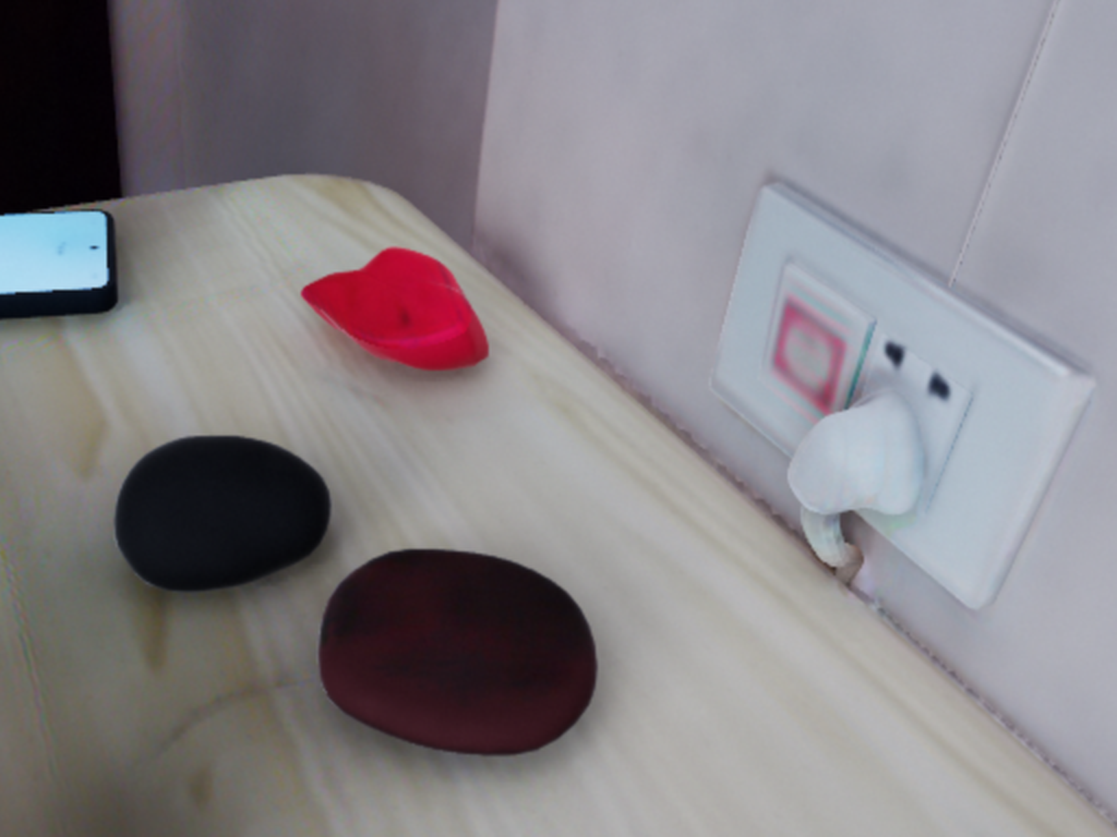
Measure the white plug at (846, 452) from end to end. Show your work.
True size ≈ 3.3 cm
Endpoints: (796, 452), (922, 452)
Apparent size = 922 - 796 = 126 px
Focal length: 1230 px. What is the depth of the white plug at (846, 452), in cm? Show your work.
Depth = focal length * true size / apparent size = 1230 * 3.3 / 126 = 32.2 cm
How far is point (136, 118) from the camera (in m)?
1.531
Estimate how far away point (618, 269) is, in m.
0.463
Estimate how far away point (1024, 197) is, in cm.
30.2
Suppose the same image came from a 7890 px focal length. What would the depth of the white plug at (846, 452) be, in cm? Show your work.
Depth = focal length * true size / apparent size = 7890 * 3.3 / 126 = 206.6 cm
